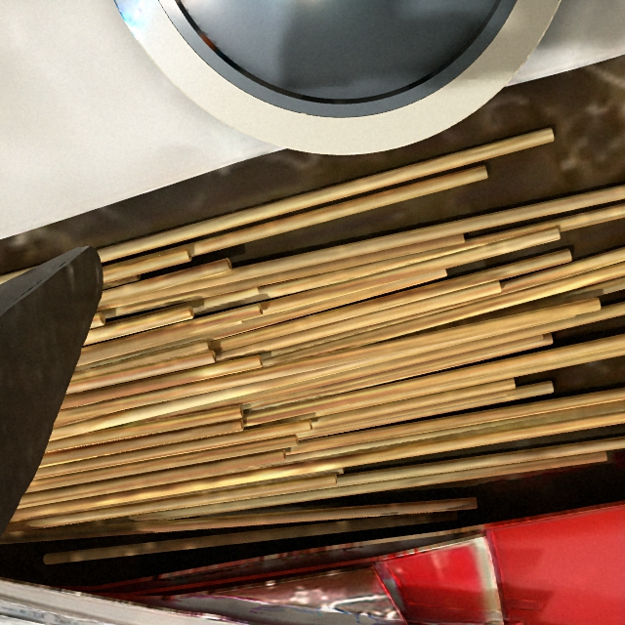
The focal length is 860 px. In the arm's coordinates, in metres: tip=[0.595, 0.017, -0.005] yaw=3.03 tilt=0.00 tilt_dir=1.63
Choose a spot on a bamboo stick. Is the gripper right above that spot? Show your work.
Bamboo stick: pixel (69, 556)
Where the gripper would land: (421, 127)
Gap right in the picture ~ -0.110 m
Gap up in the picture ~ -0.139 m
Picture right, in the arm's axes = (cos(yaw), sin(yaw)) = (cos(3.03), sin(3.03)) = (-0.994, 0.111)
Picture up, in the arm's axes = (-sin(yaw), cos(yaw)) = (-0.111, -0.994)
Move = gap right * picture right + gap up * picture up = -0.110 * (-0.994, 0.111) + (-0.139) * (-0.111, -0.994) = (0.125, 0.126) m
Goal = tip + move = (0.595, 0.017) + (0.125, 0.126) = (0.720, 0.143) m
Distance to move = sqrt(0.125**2 + 0.126**2) = 0.177 m
Lined up (within 0.02 m)? 0.177 >= 0.02, so no
